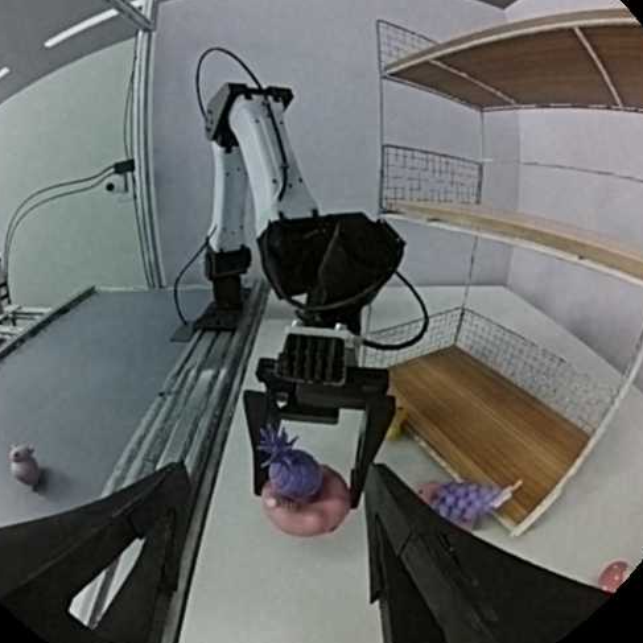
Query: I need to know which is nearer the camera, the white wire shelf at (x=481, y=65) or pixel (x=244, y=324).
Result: The white wire shelf at (x=481, y=65)
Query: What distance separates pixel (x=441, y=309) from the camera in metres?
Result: ~0.662m
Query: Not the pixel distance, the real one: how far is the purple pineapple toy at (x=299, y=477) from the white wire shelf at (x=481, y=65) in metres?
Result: ~0.374m
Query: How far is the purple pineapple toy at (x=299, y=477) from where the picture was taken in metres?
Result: ~0.164m
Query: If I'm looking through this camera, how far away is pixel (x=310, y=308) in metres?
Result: ~0.243m
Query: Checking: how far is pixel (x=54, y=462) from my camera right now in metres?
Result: ~0.232m
